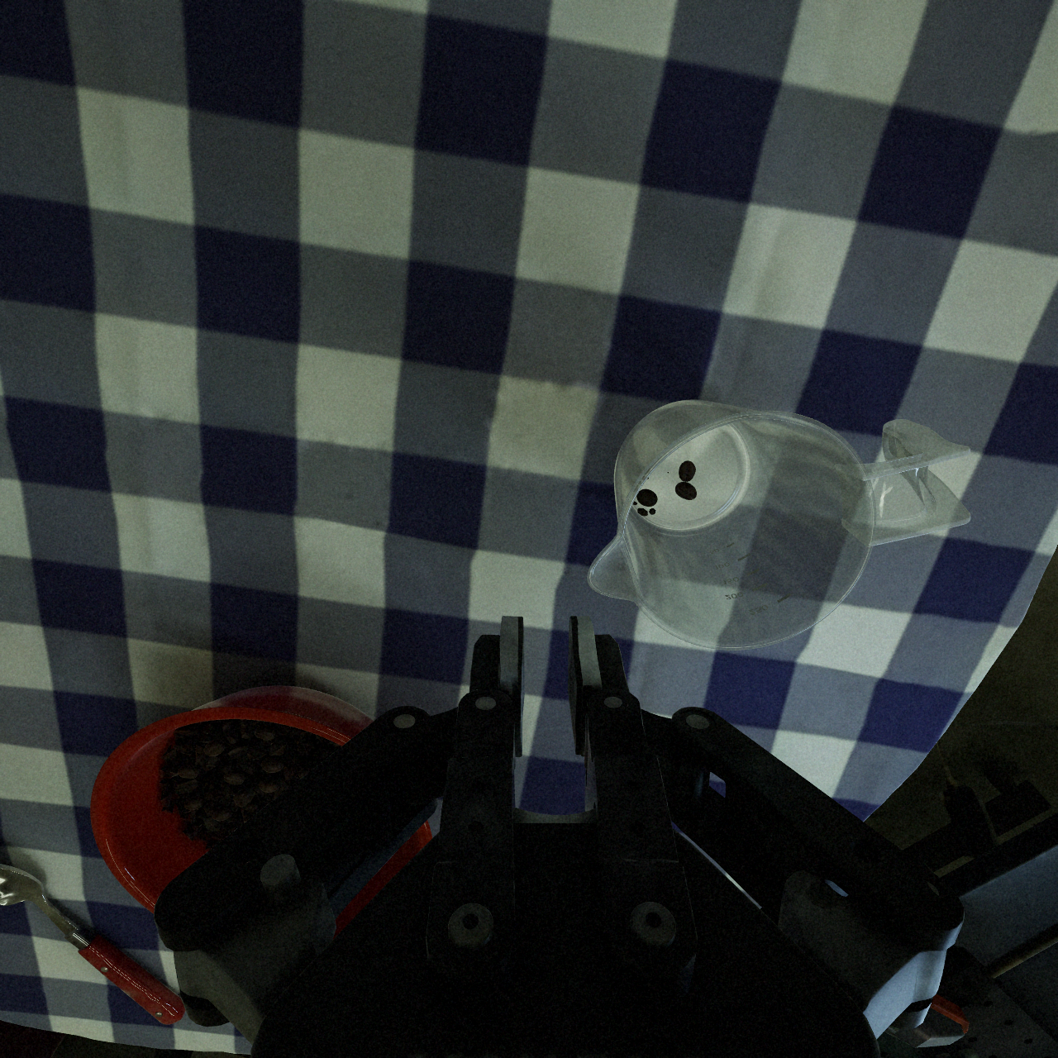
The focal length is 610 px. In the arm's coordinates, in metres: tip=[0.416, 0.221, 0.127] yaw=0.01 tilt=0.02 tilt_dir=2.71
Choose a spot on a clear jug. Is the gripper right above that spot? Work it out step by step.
Clear jug: at (813, 540)
Spot straight below the gripper: (543, 516)
Offset right in the image ≈ 0.101 m
Offset up in the image ≈ 0.012 m (measured in the arm's xy plane; from this camera angle, the point appears below the landing spot)
Image right, in the arm's axes = (cos(yaw), sin(yaw)) = (cos(0.01), sin(0.01)) = (1.000, 0.010)
Image up, in the arm's axes = (-sin(yaw), cos(yaw)) = (-0.010, 1.000)
Move = offset right × image right + offset up × image up = 0.101 × (1.000, 0.010) + 0.012 × (-0.010, 1.000) = (0.101, 0.013) m
New position = tip + move = (0.416, 0.221) + (0.101, 0.013) = (0.517, 0.234) m
Distance to move = √(0.101² + 0.013²) = 0.102 m
Lined up (within 0.02 m)? 0.102 ≥ 0.02, so no
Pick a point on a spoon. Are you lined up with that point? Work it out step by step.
Spoon: at (122, 969)
Spot straight below the gripper: (543, 516)
Offset right in the image ≈ -0.273 m
Offset up in the image ≈ -0.313 m
Image right, in the arm's axes = (cos(yaw), sin(yaw)) = (cos(0.01), sin(0.01)) = (1.000, 0.010)
Image up, in the arm's axes = (-sin(yaw), cos(yaw)) = (-0.010, 1.000)
Move = offset right × image right + offset up × image up = -0.273 × (1.000, 0.010) + (-0.313) × (-0.010, 1.000) = (-0.270, -0.316) m
New position = tip + move = (0.416, 0.221) + (-0.270, -0.316) = (0.146, -0.095) m
Distance to move = √((-0.270)² + (-0.316)²) = 0.416 m
Lined up (within 0.02 m)? 0.416 ≥ 0.02, so no
